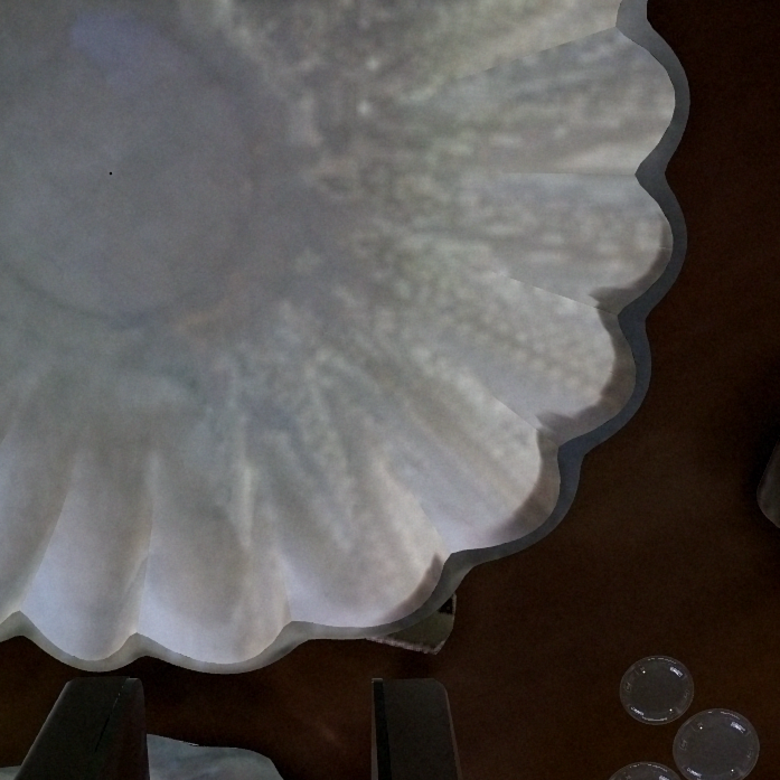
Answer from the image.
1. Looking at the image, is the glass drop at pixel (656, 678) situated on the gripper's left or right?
Hmm, right.
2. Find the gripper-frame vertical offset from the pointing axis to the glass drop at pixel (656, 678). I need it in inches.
Go 1.9 inches down.
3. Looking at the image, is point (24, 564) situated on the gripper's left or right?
Hmm, left.
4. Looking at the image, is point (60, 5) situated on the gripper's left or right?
Hmm, left.
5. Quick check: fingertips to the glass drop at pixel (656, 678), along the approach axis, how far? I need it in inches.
Close to 4.0 inches.
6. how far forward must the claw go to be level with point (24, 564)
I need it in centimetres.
Around 5.6 centimetres to go.
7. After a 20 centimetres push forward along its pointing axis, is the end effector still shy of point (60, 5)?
No.
